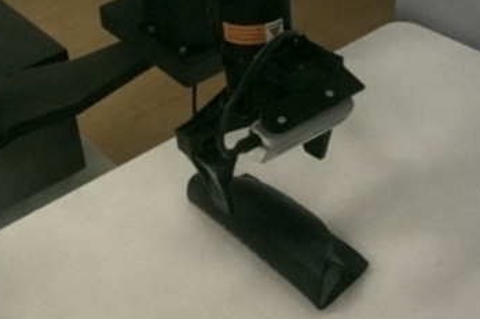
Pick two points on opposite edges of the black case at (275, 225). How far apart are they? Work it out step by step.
Actual span ≈ 6.4 cm
Opposite edges: (253, 253), (296, 201)
Apparent span = √((296 − 253)² + (253 − 201)²) = 67 px
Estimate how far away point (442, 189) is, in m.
0.737
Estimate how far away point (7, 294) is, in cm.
69.8
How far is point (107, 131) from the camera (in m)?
2.127
